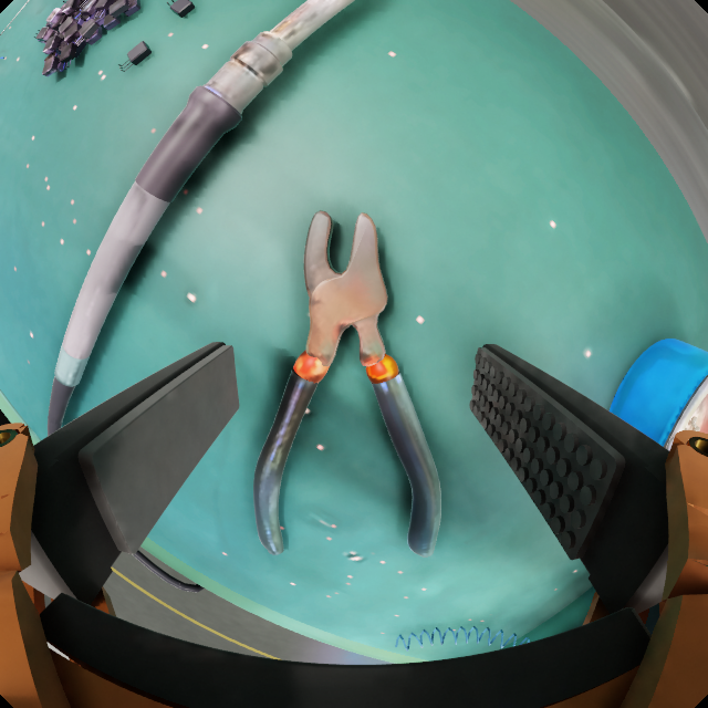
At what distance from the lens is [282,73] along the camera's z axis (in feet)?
0.320

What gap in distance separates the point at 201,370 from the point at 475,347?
98 mm

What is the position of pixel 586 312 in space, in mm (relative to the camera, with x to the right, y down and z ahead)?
(100, -18, 121)

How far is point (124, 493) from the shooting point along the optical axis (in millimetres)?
41

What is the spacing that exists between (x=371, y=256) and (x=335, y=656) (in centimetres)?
193.2

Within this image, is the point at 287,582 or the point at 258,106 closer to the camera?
the point at 258,106

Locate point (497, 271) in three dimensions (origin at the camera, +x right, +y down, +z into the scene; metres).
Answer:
(0.054, -0.031, 0.118)

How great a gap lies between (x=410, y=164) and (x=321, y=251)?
4.7 centimetres

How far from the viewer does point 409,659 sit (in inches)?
7.68

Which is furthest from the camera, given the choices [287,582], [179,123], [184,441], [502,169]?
[287,582]

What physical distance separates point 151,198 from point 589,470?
0.140 m

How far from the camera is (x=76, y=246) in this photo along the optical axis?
0.115 metres

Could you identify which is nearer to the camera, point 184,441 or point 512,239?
point 184,441

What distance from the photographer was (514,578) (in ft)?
0.540

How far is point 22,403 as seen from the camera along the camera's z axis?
0.138 metres

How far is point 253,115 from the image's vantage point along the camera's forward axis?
0.337ft

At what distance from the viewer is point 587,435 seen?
1.66 inches
